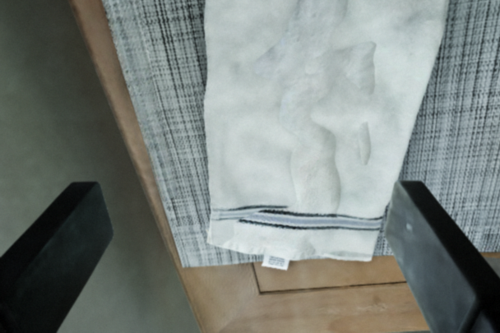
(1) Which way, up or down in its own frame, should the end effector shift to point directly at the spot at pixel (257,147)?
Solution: down
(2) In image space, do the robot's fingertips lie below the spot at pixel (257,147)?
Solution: yes
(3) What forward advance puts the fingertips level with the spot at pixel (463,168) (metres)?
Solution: 0.126 meters
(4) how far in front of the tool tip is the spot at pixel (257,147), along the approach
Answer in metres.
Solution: 0.126 meters
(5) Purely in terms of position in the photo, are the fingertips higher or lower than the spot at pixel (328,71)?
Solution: lower
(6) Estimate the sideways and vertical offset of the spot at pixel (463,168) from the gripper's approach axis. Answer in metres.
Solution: right: 0.169 meters, down: 0.078 meters
